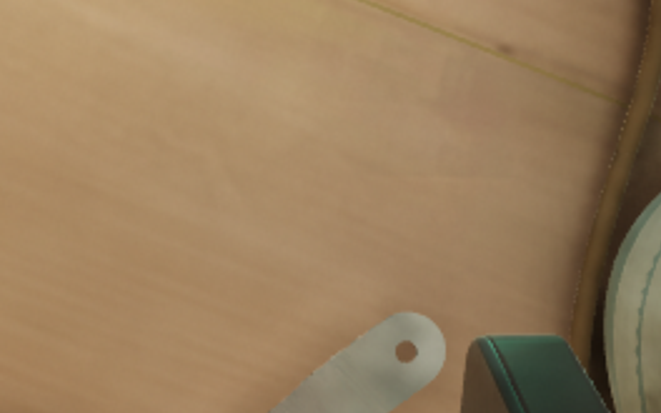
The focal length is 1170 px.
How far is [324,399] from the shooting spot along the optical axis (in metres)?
0.29

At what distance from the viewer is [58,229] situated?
317mm

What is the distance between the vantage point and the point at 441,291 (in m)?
0.34

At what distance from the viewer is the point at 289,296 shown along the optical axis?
33.0cm

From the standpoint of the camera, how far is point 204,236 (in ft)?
1.06

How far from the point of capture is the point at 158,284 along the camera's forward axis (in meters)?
0.32

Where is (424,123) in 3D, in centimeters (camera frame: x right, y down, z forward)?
(2.6, -2.3, 33.4)

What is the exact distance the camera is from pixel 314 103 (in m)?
0.33

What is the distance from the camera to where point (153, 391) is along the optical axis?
325 millimetres

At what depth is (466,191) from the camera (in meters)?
0.34
